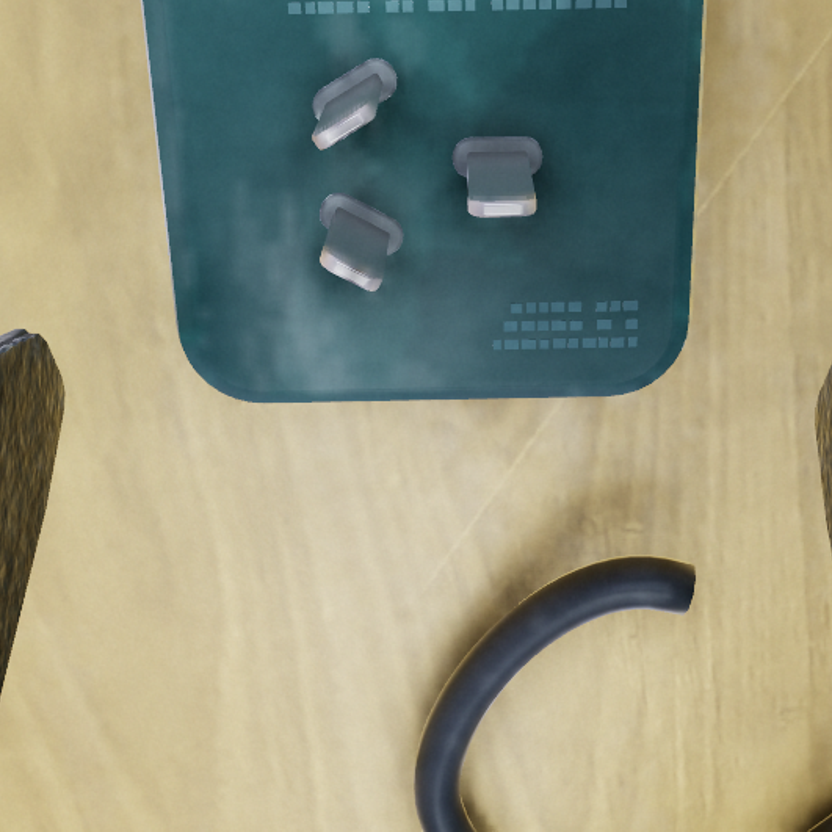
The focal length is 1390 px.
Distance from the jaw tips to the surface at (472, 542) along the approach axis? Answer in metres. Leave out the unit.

0.017

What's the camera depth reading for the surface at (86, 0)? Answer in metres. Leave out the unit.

0.192

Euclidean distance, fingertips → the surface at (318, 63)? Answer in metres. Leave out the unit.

0.027

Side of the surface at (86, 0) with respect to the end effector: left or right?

left

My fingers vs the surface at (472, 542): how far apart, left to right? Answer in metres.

0.004 right

